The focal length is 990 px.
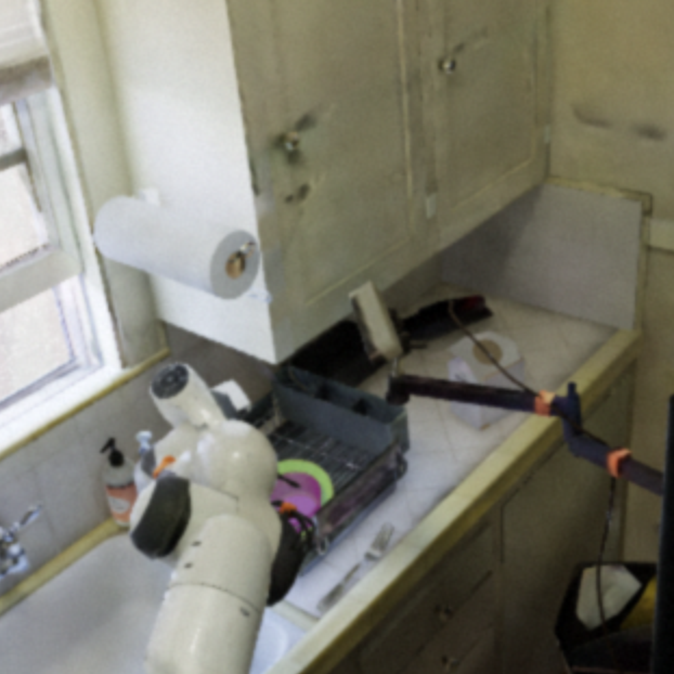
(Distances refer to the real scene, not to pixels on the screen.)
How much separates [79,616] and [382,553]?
0.591m

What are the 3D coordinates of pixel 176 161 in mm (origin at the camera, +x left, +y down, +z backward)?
(268, -293, -1636)

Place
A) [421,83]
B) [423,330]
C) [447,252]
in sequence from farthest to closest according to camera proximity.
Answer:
[447,252] → [423,330] → [421,83]

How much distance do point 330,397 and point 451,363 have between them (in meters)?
0.268

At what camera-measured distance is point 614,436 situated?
7.788ft

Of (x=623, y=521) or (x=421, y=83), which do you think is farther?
(x=623, y=521)

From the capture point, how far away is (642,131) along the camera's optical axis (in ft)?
6.895

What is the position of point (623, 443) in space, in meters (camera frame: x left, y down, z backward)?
(-0.687, 0.255, -2.433)

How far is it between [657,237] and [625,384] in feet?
1.199

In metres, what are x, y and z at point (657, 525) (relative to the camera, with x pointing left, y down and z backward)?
(-0.810, 0.476, -2.566)

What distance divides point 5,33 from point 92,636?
43.67 inches

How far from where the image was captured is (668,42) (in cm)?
198.0

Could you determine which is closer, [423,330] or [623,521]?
[423,330]

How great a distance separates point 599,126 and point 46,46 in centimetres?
119.6

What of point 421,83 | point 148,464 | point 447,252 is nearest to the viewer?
point 148,464

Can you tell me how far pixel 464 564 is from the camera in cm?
189.7

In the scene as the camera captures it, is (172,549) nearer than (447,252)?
Yes

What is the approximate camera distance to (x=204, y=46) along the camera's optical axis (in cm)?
146.6

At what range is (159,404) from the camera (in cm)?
157.4

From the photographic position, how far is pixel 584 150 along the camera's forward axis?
2.211 meters

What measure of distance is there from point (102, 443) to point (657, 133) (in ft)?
4.236

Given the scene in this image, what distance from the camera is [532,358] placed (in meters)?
2.276

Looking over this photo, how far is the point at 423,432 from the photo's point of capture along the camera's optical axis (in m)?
2.073
